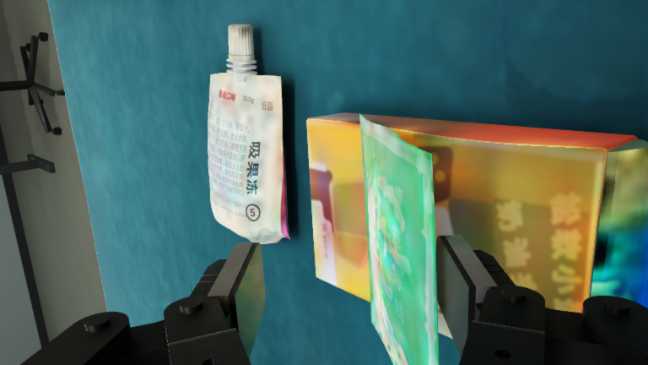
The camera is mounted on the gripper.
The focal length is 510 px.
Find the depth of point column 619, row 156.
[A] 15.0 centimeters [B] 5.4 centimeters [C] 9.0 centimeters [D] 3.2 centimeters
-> [A] 15.0 centimeters
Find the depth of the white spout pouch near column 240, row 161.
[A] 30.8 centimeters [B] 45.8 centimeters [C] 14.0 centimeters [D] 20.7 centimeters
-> [A] 30.8 centimeters
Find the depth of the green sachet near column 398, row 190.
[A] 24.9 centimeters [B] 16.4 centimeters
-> [B] 16.4 centimeters
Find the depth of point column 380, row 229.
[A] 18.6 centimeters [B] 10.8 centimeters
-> [A] 18.6 centimeters
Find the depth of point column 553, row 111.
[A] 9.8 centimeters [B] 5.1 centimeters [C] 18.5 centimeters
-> [C] 18.5 centimeters
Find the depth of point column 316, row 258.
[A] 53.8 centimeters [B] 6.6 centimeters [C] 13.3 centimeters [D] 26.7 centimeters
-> [D] 26.7 centimeters
